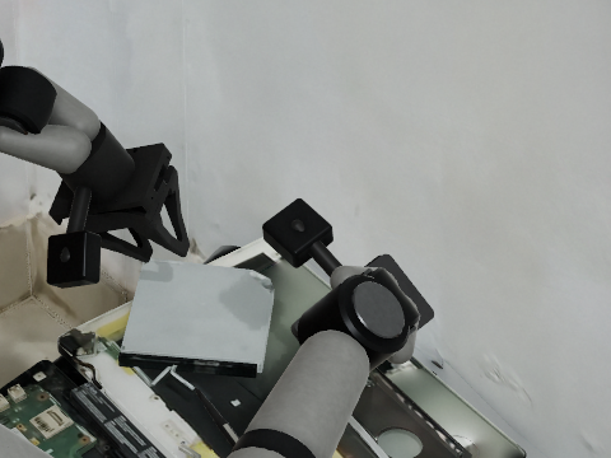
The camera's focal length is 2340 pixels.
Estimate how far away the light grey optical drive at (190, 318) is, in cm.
208.7
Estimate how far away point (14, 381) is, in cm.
203.0
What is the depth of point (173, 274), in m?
2.114
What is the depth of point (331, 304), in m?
1.677
